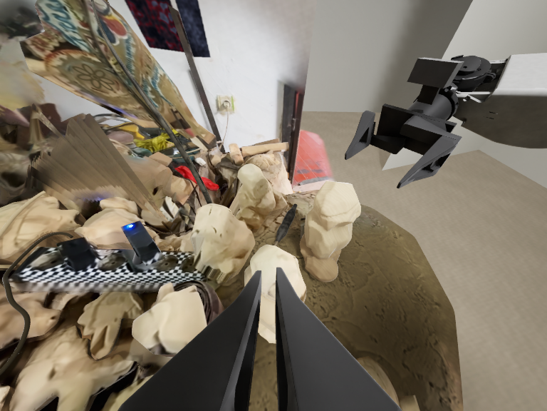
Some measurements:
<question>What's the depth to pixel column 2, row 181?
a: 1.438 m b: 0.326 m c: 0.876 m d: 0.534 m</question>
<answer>d</answer>
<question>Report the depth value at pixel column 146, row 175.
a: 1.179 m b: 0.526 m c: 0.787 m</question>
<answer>b</answer>
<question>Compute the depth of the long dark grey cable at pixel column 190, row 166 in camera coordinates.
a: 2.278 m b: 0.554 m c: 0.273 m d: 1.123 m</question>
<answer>c</answer>
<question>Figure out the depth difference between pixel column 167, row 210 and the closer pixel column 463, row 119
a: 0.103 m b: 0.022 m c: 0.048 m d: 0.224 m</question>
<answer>d</answer>
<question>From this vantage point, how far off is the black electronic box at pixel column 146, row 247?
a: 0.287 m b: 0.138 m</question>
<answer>a</answer>
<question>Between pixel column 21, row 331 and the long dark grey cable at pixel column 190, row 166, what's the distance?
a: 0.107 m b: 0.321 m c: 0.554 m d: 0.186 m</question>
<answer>b</answer>
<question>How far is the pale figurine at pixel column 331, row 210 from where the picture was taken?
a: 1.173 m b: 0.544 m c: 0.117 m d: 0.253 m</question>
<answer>d</answer>
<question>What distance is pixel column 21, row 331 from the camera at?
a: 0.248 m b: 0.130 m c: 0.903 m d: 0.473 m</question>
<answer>a</answer>
